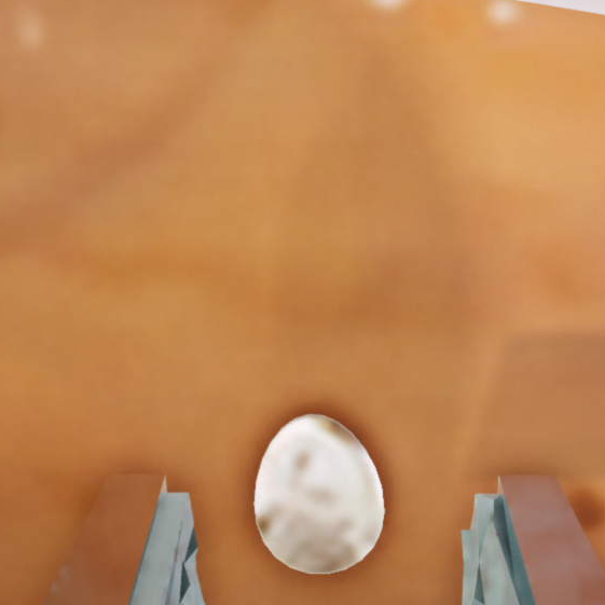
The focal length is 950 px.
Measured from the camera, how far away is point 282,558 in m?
0.10

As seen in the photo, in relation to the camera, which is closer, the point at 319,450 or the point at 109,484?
the point at 109,484

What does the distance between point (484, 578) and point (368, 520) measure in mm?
33

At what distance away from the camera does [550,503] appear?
0.07 m

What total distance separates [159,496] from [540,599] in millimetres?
29

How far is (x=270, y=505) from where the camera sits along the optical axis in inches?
3.93

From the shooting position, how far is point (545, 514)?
6.9 cm

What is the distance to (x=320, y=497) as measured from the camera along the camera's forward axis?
9.9cm

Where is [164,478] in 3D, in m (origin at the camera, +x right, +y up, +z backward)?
(-0.011, -0.014, -0.074)

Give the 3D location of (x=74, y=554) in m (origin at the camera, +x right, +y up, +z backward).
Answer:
(-0.016, -0.017, -0.066)

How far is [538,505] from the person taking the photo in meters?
0.07

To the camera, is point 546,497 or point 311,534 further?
point 311,534

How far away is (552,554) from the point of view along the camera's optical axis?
0.212 feet

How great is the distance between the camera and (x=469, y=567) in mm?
72

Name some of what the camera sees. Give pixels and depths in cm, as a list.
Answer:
- speckled egg-shaped disc (302, 473): 9.9 cm

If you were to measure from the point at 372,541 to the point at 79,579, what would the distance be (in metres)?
0.04
